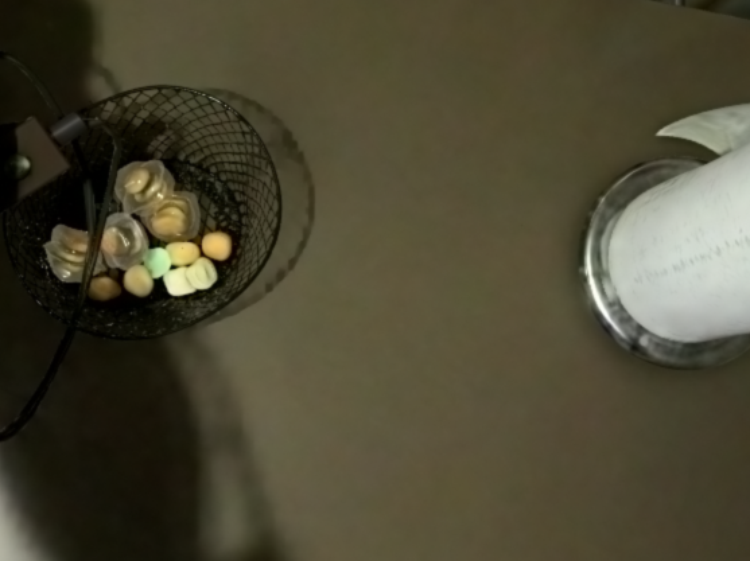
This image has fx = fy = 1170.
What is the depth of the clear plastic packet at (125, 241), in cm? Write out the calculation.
True size ≈ 4.2 cm
Edge pixels: (120, 268), (131, 216)
Size in the image = √((131 − 120)² + (268 − 216)²) = 53 px
Depth = focal length × true size / size in the image = 1170 × 4.2 / 53 = 92.7 cm
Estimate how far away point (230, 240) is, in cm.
93.6
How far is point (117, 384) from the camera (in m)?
0.918
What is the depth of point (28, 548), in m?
0.893
